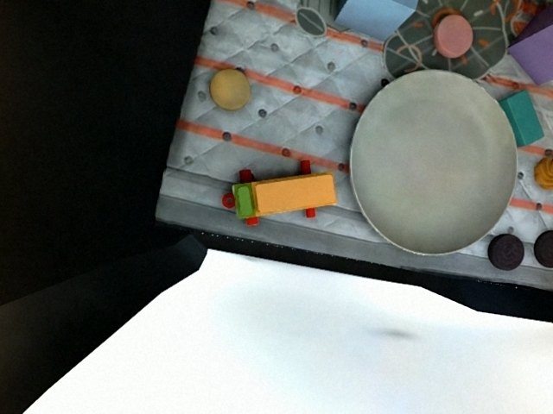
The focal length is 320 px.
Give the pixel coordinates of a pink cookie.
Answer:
(447, 37)

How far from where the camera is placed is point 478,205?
1.210 ft

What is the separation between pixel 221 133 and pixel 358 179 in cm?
15.2

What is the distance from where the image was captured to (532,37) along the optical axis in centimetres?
34.4

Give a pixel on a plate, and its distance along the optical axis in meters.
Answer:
[463, 172], 0.367 meters

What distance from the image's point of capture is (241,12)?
1.065 feet

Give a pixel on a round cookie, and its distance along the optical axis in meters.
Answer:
[234,88], 0.318 meters

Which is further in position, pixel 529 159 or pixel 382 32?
pixel 529 159

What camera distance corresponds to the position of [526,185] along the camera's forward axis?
387mm

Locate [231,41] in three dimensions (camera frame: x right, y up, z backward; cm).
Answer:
(-4.6, 16.8, -32.5)

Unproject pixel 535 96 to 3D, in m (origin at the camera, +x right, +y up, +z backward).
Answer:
(0.310, 0.133, -0.383)

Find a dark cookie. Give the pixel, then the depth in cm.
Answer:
[504,257], 37.1 cm

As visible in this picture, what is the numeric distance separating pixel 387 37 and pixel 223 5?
0.572 ft

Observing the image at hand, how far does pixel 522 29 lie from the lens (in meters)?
0.379

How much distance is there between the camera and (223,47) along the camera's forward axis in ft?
1.060

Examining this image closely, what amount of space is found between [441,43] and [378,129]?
11.9cm

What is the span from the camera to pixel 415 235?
0.358 metres

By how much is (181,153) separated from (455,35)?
32.5 cm

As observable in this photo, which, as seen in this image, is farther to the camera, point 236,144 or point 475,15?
point 475,15

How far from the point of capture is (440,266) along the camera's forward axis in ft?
1.212
